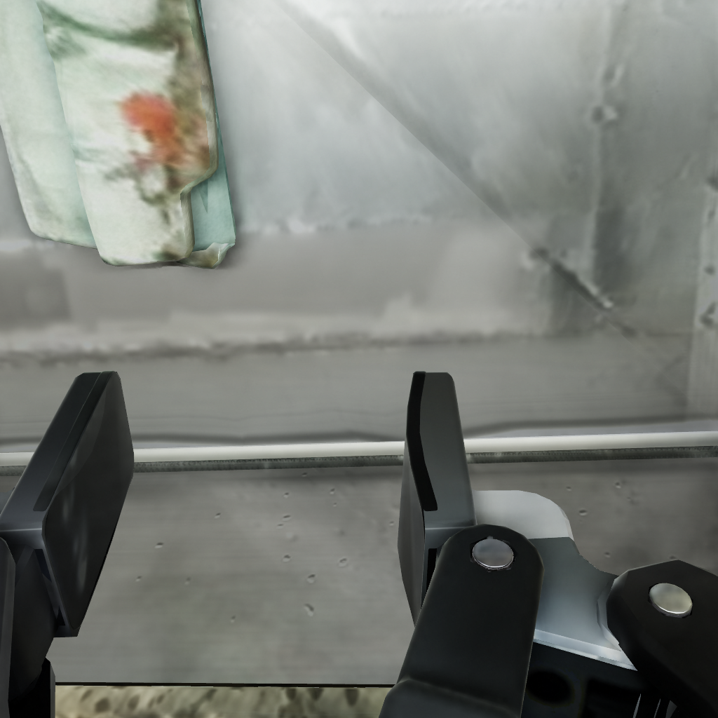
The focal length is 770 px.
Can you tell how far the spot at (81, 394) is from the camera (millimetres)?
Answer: The z-distance from the camera to the spot at (81, 394) is 119 millimetres.
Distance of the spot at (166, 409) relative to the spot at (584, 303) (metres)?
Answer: The 3D distance between the spot at (584, 303) and the spot at (166, 409) comes to 0.200 metres.
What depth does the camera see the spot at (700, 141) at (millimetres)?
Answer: The spot at (700, 141) lies at roughly 296 millimetres from the camera.
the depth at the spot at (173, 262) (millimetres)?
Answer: Seen from the camera, the spot at (173, 262) lies at a depth of 341 millimetres.
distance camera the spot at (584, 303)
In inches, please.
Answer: From where the picture was taken, the spot at (584, 303) is about 13.0 inches away.
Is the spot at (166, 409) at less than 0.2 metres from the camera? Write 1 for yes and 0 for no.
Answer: 0
